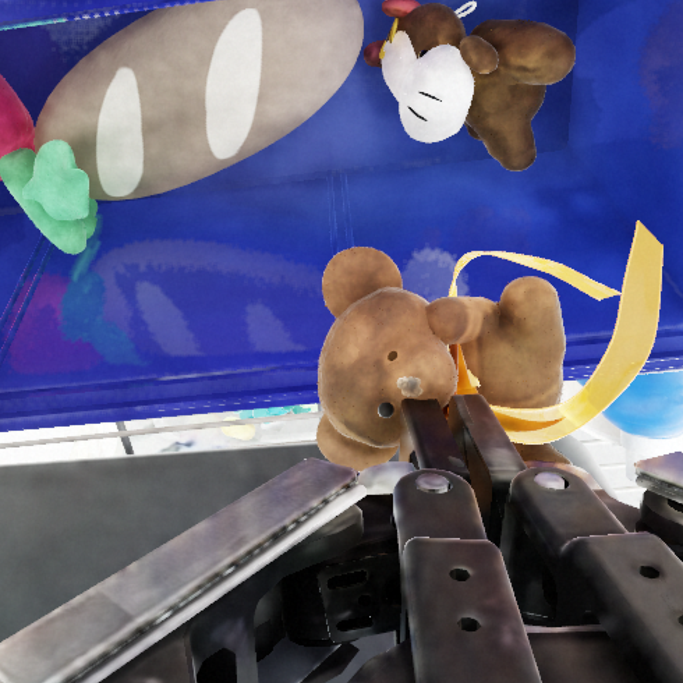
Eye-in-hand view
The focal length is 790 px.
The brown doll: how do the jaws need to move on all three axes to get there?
right by 25 millimetres, up by 74 millimetres and forward by 129 millimetres
